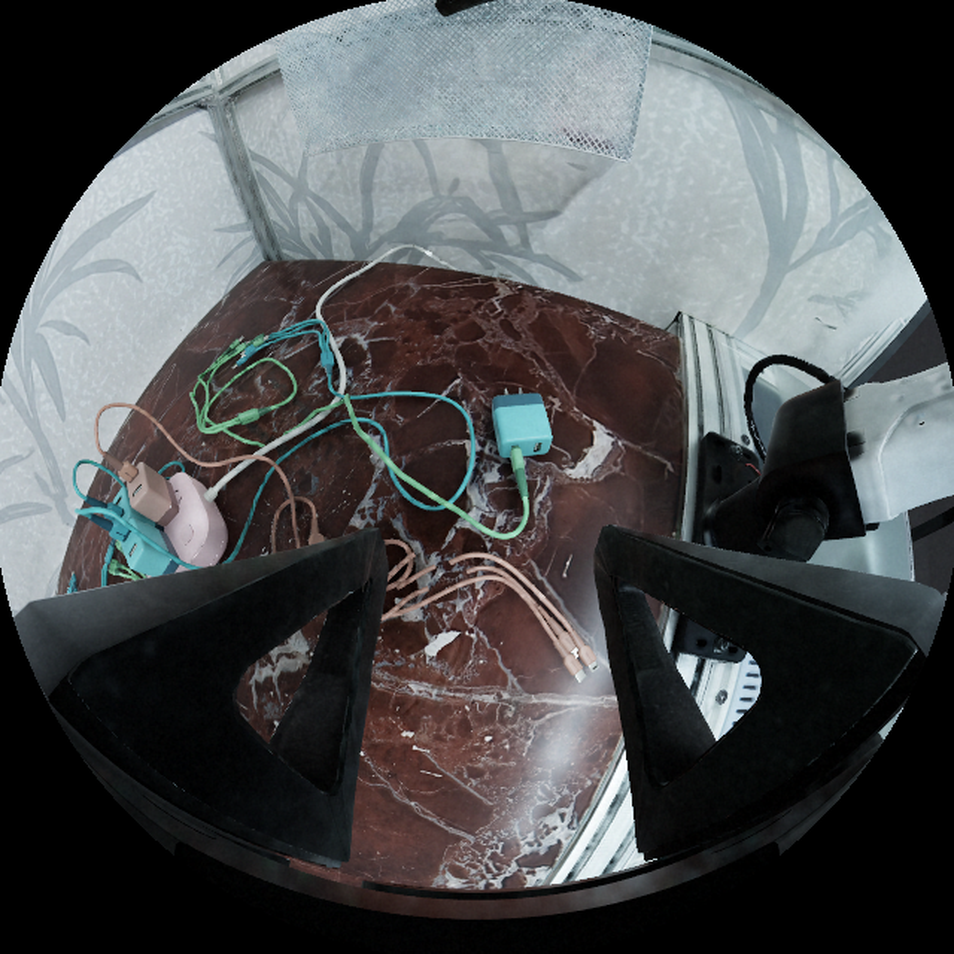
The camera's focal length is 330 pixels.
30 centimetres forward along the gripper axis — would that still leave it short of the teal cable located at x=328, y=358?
Nope
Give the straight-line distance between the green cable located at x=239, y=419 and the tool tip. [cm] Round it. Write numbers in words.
Thirty centimetres
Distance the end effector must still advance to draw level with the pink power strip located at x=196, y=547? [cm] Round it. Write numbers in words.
Ten centimetres
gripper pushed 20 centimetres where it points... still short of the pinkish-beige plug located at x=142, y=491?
Nope
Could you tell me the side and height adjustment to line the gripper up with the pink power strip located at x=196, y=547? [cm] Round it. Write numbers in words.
Left: twenty-three centimetres / down: eight centimetres
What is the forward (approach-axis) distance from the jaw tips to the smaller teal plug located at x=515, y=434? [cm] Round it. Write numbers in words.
Seventeen centimetres
